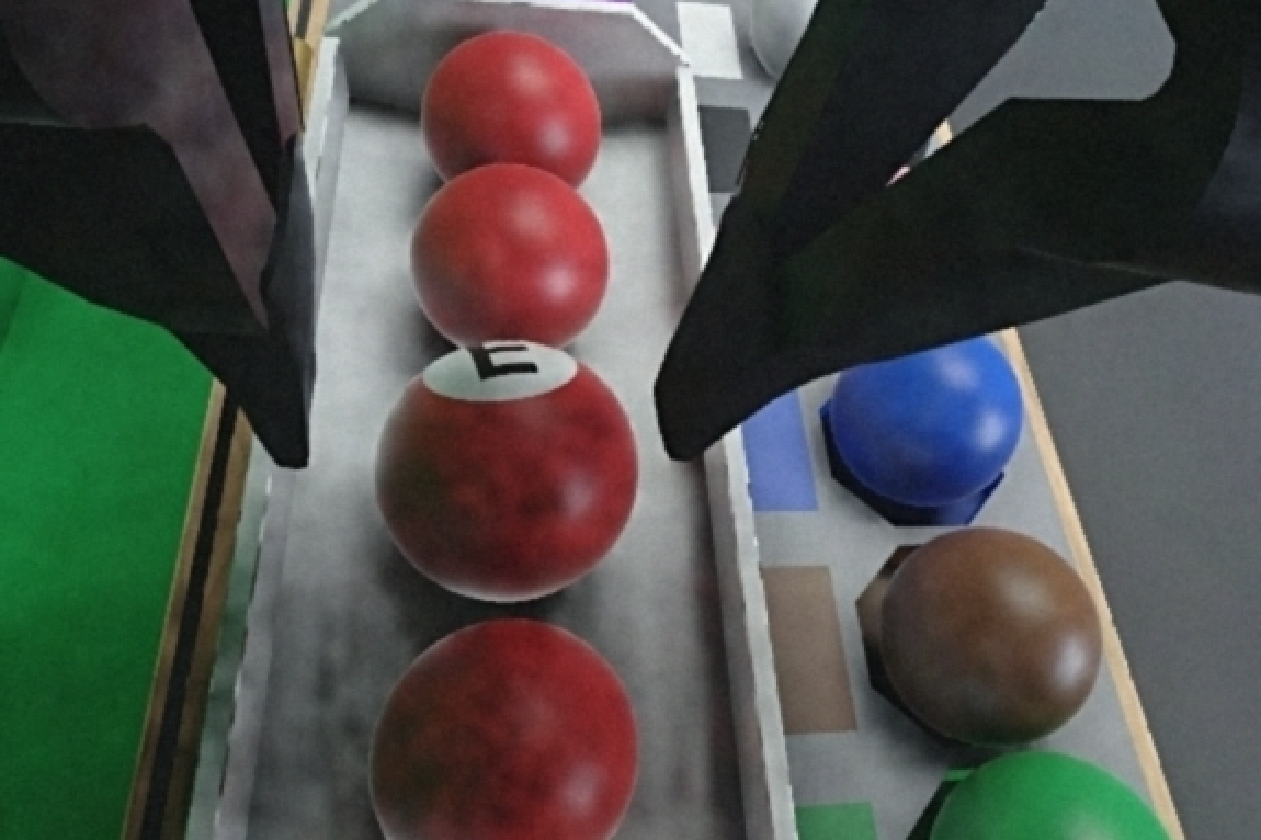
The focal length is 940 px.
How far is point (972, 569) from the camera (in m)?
0.12
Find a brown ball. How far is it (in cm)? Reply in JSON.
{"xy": [977, 676], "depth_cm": 11.7}
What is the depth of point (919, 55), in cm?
8.5
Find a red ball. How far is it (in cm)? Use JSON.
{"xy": [455, 779], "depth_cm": 9.2}
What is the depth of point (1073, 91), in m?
0.28
